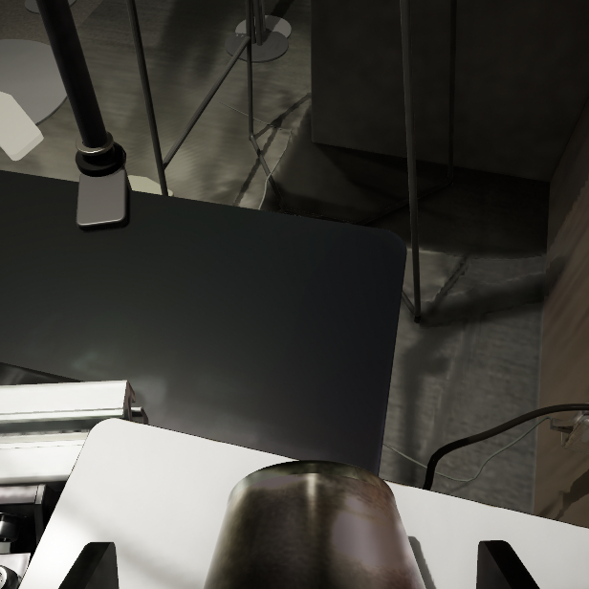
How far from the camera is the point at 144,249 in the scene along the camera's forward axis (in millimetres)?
327

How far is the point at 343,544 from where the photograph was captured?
130 millimetres

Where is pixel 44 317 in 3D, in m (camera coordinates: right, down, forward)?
(-0.132, 0.012, 0.299)

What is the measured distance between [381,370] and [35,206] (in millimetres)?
232

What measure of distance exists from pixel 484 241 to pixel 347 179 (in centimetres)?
36.5

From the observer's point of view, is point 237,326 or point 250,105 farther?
point 250,105

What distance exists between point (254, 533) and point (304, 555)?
1.5 centimetres

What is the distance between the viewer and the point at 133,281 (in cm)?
31.3

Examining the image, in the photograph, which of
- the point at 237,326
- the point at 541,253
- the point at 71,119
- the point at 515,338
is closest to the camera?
the point at 237,326

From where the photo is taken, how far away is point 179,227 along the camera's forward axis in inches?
13.27

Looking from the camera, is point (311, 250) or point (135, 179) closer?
point (311, 250)

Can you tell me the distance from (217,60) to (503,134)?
899mm

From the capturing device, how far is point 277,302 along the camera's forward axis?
0.305 meters

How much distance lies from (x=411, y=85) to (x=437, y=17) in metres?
0.496

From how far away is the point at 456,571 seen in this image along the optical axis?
0.179 m

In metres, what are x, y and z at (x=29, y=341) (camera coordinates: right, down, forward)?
(-0.136, 0.024, 0.291)

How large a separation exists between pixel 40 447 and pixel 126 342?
9.1 centimetres

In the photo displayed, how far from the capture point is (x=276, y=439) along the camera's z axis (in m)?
0.260

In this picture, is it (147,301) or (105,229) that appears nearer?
(147,301)

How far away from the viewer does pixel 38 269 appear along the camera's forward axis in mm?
319

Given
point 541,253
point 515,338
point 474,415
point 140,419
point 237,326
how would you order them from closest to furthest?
point 140,419 → point 237,326 → point 474,415 → point 515,338 → point 541,253

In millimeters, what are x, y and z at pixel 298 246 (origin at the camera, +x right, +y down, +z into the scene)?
(2, -28, 328)

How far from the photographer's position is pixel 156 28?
184.9 cm
